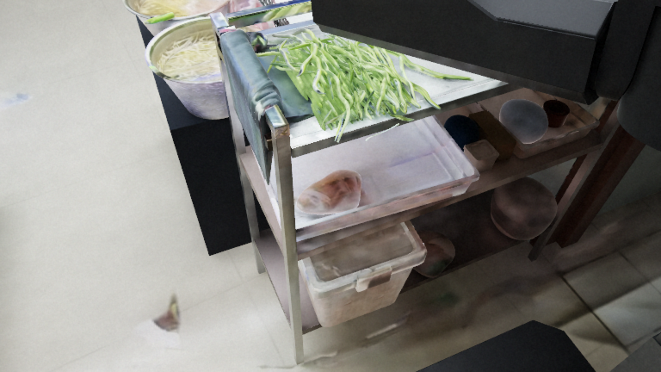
Prompt: From this vantage point, how far off is the bag @ (x=335, y=194)?
Response: approximately 1.12 meters

Prompt: Depth-wise, the brown rounded container @ (x=522, y=219) or the loose green bean @ (x=406, y=64): which comes first?
Response: the loose green bean

Prompt: Looking at this photo, what's the depth of point (x=483, y=176)?
Response: approximately 1.25 meters

Prompt: Which one is less deep in the scene, point (x=337, y=210) or point (x=406, y=11)?
Response: point (x=406, y=11)

Prompt: what's the real distance the bag @ (x=335, y=194) to the loose green bean @ (x=406, y=64)
Response: approximately 0.34 meters

Prompt: At what distance from the camera does point (x=204, y=157) appear?
Response: approximately 1.44 meters

Prompt: What's the distance to point (x=206, y=102) from the camera position?
Response: approximately 1.28 meters

Prompt: Tell me the distance between the camera and point (x=262, y=24).
Response: approximately 1.37 meters

